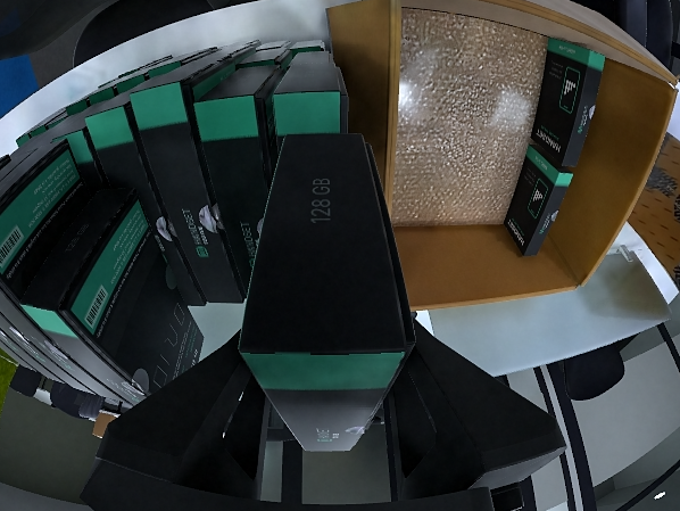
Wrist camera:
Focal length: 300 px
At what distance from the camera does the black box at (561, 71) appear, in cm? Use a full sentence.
From the lens, the black box at (561, 71) is about 32.5cm away.
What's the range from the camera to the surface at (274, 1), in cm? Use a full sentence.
Relative to the camera, the surface at (274, 1) sits at a depth of 31.6cm.
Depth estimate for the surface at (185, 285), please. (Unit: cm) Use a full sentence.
The surface at (185, 285) is at a depth of 24.9cm.
